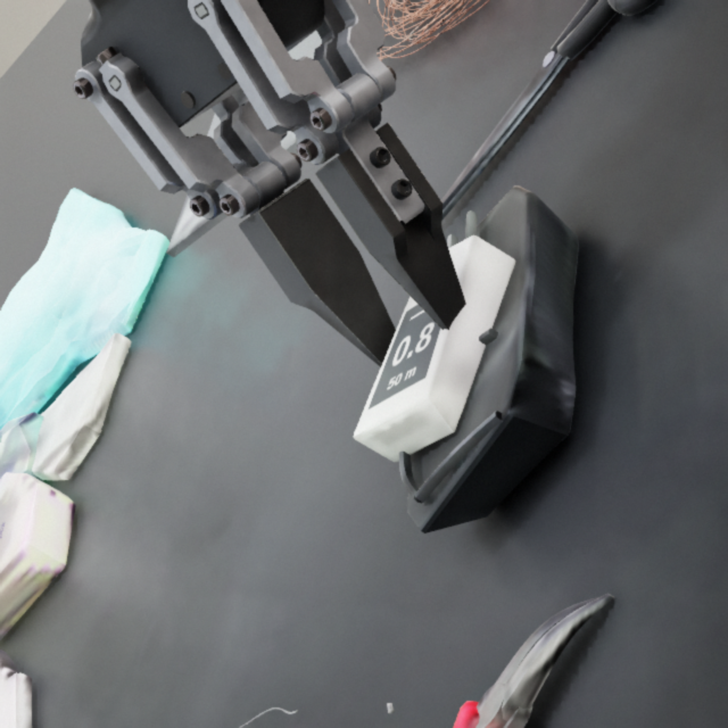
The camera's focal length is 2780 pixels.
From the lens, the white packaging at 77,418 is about 1122 millimetres away.
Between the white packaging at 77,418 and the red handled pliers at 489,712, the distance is 499 millimetres.
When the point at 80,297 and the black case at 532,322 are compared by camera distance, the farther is the point at 80,297.
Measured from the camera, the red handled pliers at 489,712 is 647 millimetres away.
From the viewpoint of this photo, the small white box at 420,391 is 732 millimetres away.
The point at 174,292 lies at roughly 1128 millimetres from the camera.
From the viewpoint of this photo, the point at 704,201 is 722 millimetres away.
